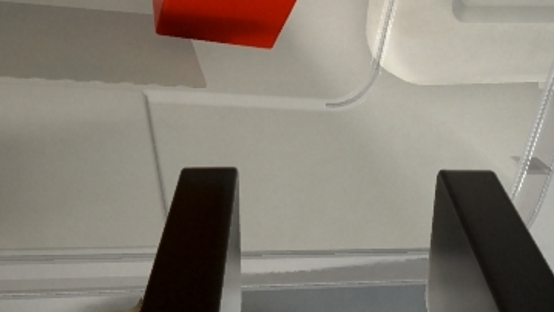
What's the distance from my viewpoint to the point at (204, 238) in cm? Just the number.
Answer: 7
What's the distance from my viewpoint to the point at (530, 275) in cm? Just the number.
Answer: 7
What's the distance from my viewpoint to the point at (516, 294) in cm? Just the number.
Answer: 6
